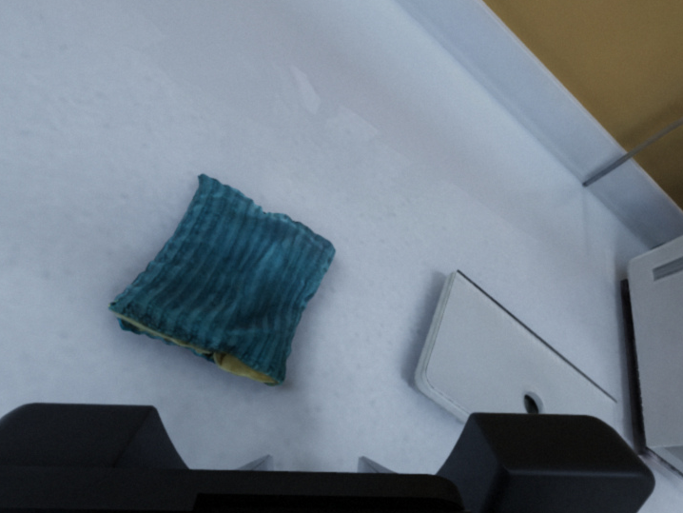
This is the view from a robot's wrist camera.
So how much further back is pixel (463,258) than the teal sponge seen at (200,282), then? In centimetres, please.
Around 15.5 centimeters deeper.
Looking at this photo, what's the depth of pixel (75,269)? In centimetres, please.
It's roughly 17.2 centimeters from the lens.
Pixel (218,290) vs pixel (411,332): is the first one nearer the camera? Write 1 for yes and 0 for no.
1
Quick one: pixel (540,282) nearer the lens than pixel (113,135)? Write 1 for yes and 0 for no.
0
